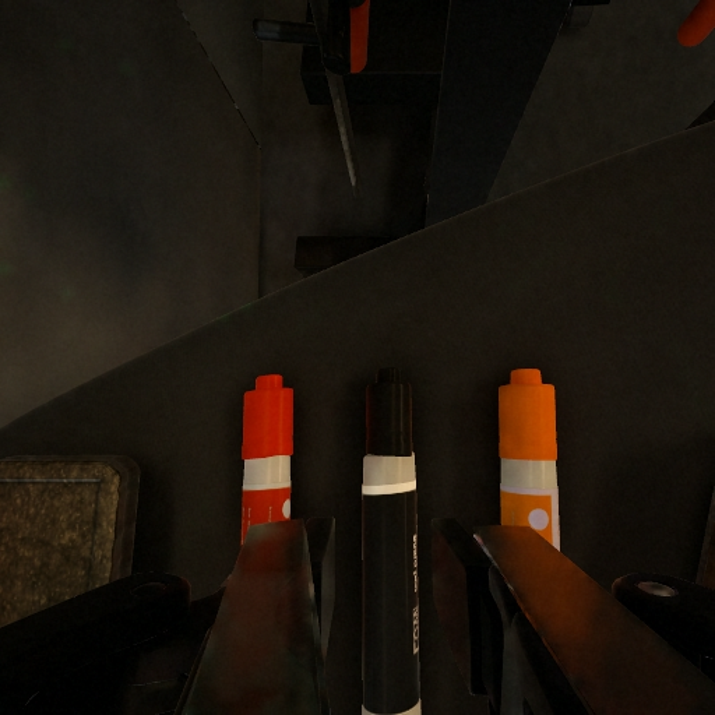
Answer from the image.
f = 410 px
how far away is the black marker near <384, 489> from point <383, 496>
Measure in centimeters. Reply in plain English. The direct distance between point <383, 496> and the black marker near <384, 489> works out to 0.2 cm.
Camera distance of the black marker near <384, 489> (centimeters)? Reply in plain English. The depth at the black marker near <384, 489> is 13.6 cm.
How far from the camera would you say point <383, 496> is (centimeters)? Reply in plain English. Looking through the camera, point <383, 496> is about 13.5 cm away.
How far away does point <144, 268> sit from the point where this was shot (centimeters)? Reply in plain English. The photo places point <144, 268> at a depth of 52.9 cm.
In this picture, how far from the camera is point <164, 577> (centimeters)? Reply in plain English. The distance between the camera and point <164, 577> comes out to 6.8 cm.
What depth does the camera see point <453, 461> at (centimeters)? Reply in plain English. In this image, the depth of point <453, 461> is roughly 15.1 cm.
